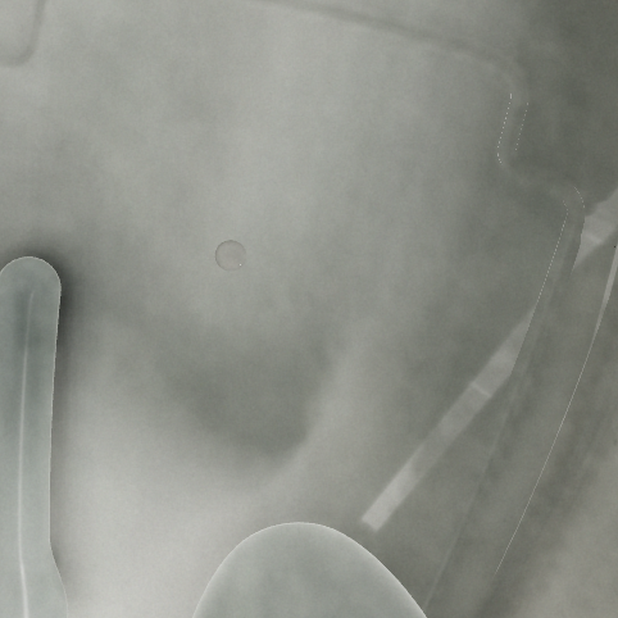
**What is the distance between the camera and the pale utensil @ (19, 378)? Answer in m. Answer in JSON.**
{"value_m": 0.119}

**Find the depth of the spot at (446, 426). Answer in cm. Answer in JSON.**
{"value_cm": 14.1}

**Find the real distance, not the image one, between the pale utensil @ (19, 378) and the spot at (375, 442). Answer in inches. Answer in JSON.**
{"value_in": 3.1}

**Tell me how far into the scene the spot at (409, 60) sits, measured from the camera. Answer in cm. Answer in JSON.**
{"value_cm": 11.7}

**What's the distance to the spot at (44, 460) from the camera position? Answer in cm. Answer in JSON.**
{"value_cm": 12.8}

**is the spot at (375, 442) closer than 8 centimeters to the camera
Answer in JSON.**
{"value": false}

